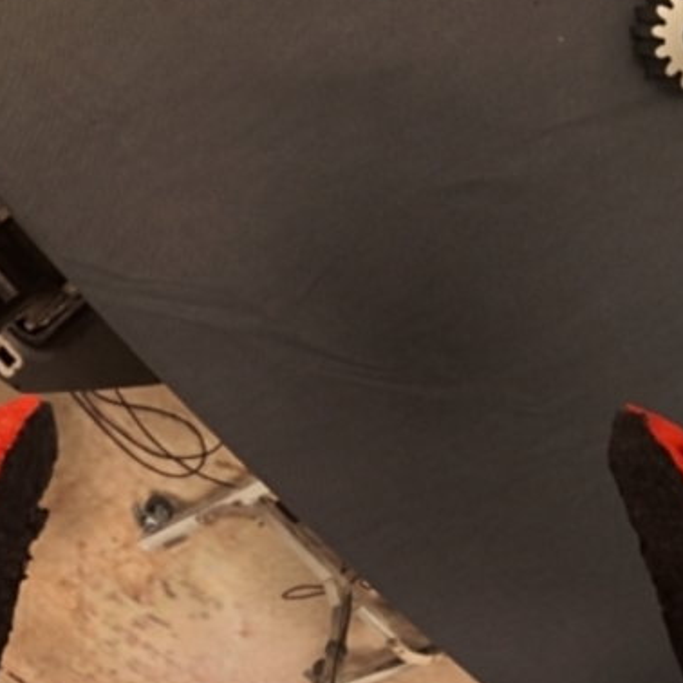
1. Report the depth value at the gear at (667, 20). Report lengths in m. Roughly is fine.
0.20 m
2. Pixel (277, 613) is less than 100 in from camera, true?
yep
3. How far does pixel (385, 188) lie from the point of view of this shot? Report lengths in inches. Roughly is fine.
11 in
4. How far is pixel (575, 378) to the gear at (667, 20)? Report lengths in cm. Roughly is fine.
16 cm
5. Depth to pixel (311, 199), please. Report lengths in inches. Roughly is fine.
11 in
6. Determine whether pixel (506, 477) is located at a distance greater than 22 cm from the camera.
yep
